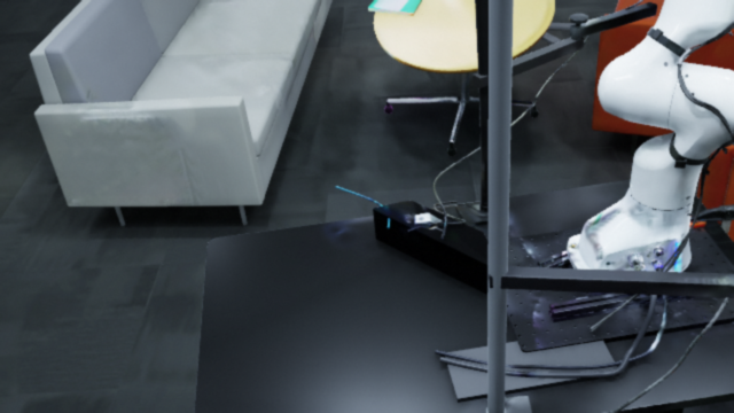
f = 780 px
[INFO] range the sofa located at (216, 122) to the surface at (434, 217) (feet): 4.5
[INFO] less depth (the surface at (434, 217) vs the sofa located at (216, 122)): surface at (434, 217)
[INFO] the surface at (492, 327) vs the surface at (548, 296) farther: surface at (548, 296)
[INFO] deeper object, the surface at (310, 258) vs the surface at (461, 341): surface at (310, 258)
[INFO] farther object (the surface at (700, 51) | the surface at (486, 139)): surface at (700, 51)
